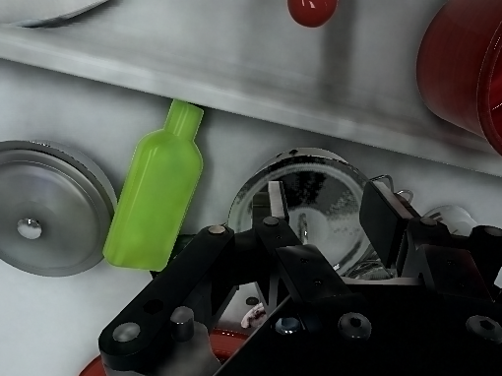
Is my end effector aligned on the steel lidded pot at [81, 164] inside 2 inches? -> no
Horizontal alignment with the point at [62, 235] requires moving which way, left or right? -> left
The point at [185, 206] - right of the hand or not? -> no
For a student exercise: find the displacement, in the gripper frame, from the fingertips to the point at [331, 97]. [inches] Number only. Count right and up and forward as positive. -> [0.7, 1.2, 3.4]
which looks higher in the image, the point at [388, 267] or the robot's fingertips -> the robot's fingertips
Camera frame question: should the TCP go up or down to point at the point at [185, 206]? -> down
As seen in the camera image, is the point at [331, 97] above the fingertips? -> yes
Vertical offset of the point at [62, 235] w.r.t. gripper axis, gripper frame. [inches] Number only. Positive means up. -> -2.0
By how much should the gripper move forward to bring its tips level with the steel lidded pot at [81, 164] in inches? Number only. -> 2.5
